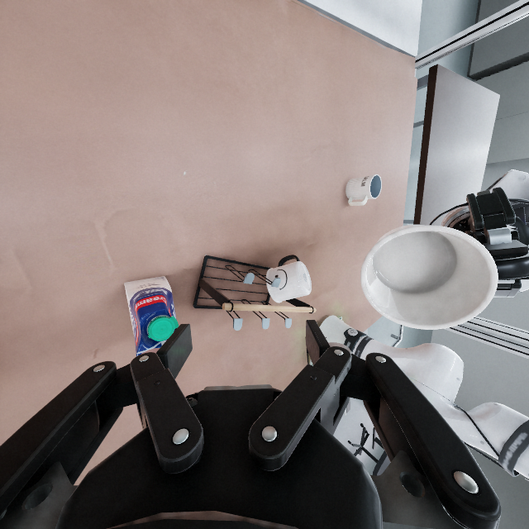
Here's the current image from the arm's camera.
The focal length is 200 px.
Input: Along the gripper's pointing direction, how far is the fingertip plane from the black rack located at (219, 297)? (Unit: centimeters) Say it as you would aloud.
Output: Twenty-two centimetres
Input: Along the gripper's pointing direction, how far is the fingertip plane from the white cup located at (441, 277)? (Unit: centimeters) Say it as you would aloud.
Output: Seven centimetres
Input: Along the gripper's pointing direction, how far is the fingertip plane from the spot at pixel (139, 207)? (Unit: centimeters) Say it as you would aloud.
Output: Twenty-five centimetres
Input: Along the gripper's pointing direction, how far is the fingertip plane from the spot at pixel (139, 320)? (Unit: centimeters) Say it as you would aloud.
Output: Ten centimetres
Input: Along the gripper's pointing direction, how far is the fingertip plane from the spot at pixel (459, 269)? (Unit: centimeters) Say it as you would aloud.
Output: Five centimetres
